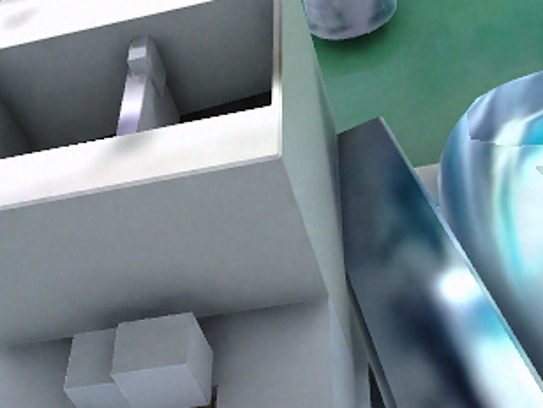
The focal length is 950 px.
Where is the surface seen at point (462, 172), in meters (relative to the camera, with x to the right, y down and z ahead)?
(0.075, -0.012, 0.374)

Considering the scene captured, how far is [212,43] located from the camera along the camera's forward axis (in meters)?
0.347

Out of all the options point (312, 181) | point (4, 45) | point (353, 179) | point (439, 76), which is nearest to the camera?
point (312, 181)

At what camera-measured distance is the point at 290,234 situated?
0.292 metres

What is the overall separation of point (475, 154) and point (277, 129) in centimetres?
11.6

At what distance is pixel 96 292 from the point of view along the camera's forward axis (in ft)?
1.028

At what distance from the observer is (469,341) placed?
0.325 m

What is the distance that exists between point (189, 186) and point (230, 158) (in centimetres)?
1.5

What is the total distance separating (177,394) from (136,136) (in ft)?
0.265

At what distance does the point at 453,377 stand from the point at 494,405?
0.056 ft

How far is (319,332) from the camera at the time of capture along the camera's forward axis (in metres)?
0.305

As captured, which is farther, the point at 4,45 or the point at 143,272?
the point at 4,45

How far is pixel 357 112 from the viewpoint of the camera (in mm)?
512

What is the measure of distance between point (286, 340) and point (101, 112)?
0.412 feet

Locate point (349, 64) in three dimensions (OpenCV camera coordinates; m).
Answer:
(0.045, -0.079, 0.542)

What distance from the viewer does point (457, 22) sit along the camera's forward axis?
54.3cm

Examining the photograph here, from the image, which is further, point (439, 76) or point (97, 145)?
point (439, 76)

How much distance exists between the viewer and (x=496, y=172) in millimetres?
345

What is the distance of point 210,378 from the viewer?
11.91 inches

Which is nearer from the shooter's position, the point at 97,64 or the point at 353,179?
the point at 97,64

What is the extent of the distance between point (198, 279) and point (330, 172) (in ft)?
0.286

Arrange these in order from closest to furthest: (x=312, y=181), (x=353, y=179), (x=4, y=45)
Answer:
(x=312, y=181) < (x=4, y=45) < (x=353, y=179)

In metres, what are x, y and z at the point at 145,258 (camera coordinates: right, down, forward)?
(-0.040, 0.017, 0.301)
